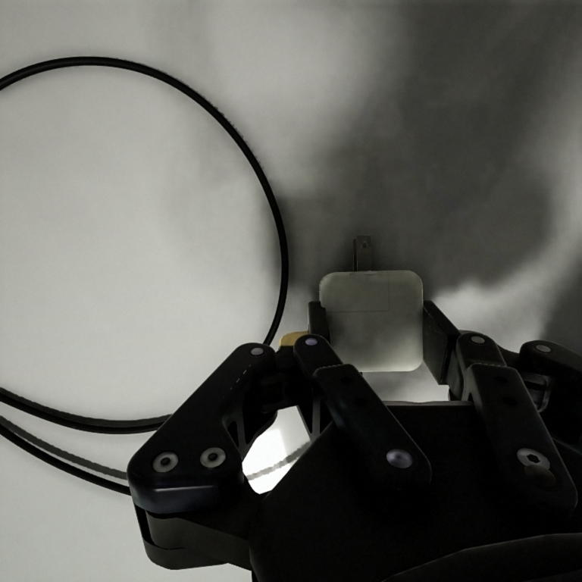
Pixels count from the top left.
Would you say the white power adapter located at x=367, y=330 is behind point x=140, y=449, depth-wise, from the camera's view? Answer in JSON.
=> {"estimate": true}
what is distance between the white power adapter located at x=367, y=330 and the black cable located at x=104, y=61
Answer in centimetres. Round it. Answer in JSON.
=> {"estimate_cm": 18}
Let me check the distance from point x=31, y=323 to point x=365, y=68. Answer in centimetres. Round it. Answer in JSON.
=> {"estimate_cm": 22}
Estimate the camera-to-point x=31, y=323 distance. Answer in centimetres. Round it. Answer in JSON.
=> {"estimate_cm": 19}
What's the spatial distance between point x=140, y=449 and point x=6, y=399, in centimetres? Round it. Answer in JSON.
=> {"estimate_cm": 17}
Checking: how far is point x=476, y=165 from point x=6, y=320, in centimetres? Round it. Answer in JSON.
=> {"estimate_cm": 26}
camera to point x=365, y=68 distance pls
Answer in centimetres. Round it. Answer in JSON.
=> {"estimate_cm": 17}
